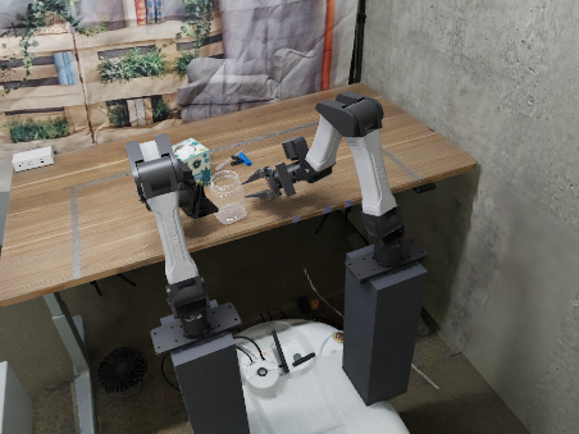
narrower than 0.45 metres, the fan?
Yes.

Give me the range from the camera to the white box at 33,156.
Around 1.76 metres.

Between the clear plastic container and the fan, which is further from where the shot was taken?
The fan.

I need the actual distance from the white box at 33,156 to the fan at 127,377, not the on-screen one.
Around 0.95 metres.

